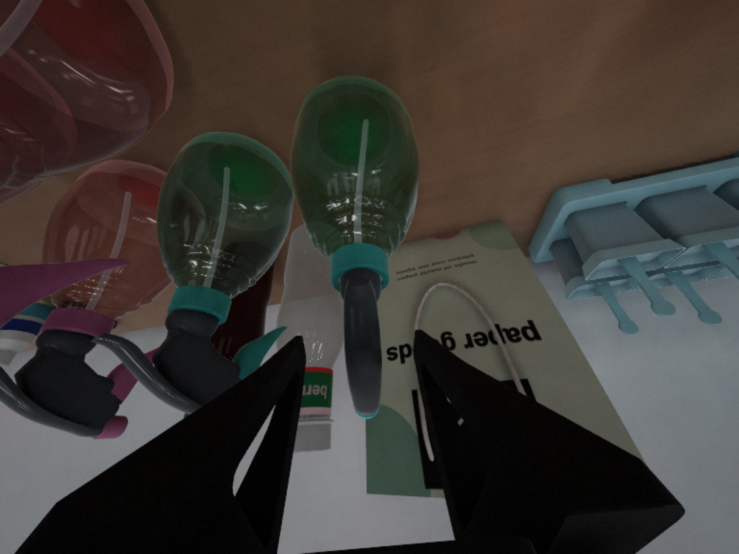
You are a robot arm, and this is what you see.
Q1. Which one is more distant from the lens: the light blue popsicle mold near (687, 178) or pixel (647, 352)?
A1. Pixel (647, 352) lies farther out.

Q2. Let me know the depth of the green spray bottle near (366, 188). No need to be exact.
A2. Close to 12 centimetres.

Q3. Tell me the distance from the viewpoint to pixel (276, 425). No need to be exact.
A3. Looks like 9 centimetres.

